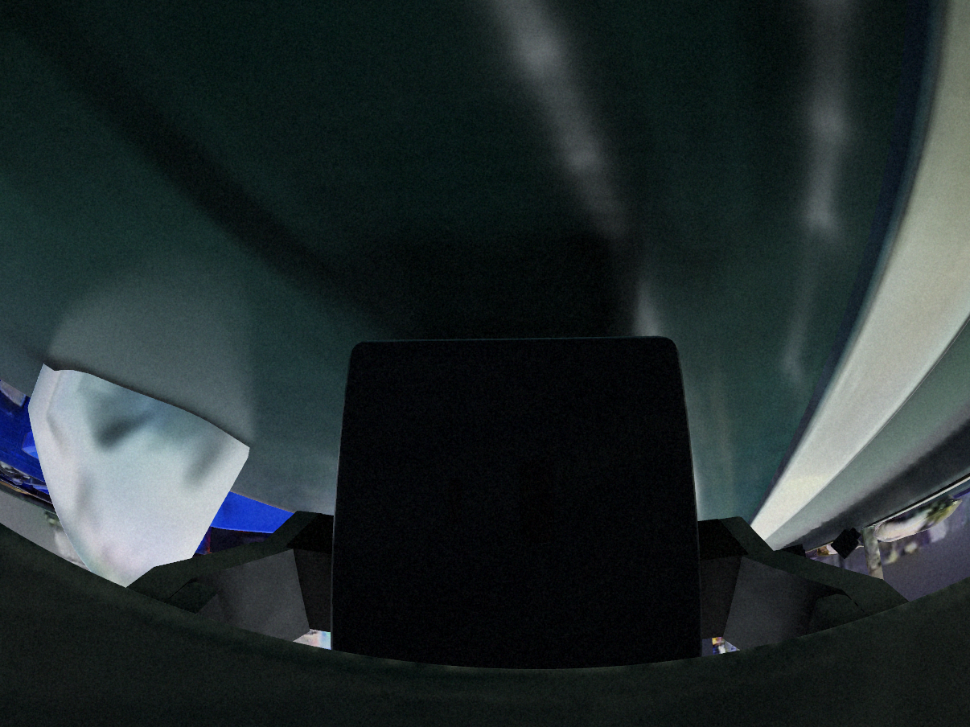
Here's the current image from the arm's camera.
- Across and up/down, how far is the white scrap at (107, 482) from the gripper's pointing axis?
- You'd move 15.4 centimeters left and 1.7 centimeters down.
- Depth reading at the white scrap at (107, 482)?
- Maybe 12.6 centimeters.
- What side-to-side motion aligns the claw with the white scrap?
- About 15.4 centimeters left, I think.
